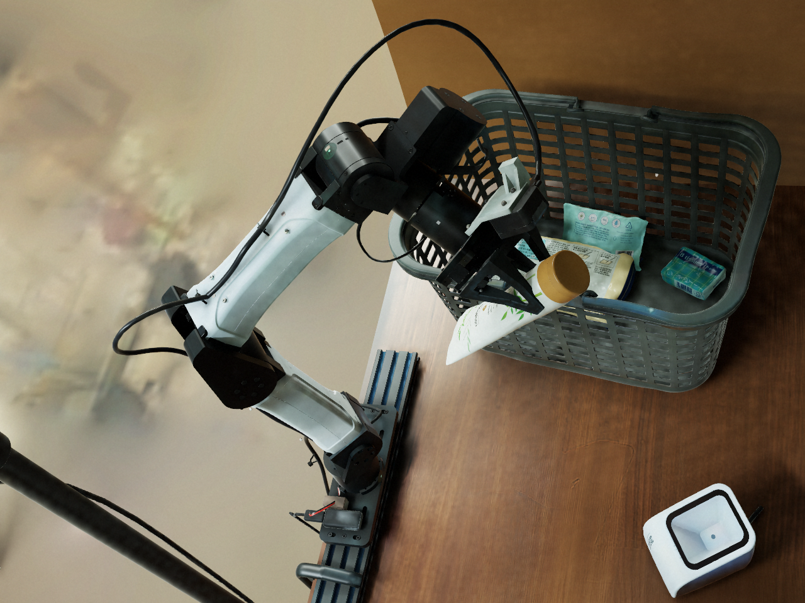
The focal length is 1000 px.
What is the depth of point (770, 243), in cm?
143.0
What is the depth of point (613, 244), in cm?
141.1
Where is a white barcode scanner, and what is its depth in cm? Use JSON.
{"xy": [682, 544], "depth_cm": 118.0}
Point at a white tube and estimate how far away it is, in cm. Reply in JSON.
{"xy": [567, 284], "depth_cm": 95.8}
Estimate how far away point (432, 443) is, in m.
1.396
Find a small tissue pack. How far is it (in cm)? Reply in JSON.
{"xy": [690, 262], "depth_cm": 138.9}
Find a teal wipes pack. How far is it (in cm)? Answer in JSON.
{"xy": [631, 231], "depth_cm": 139.7}
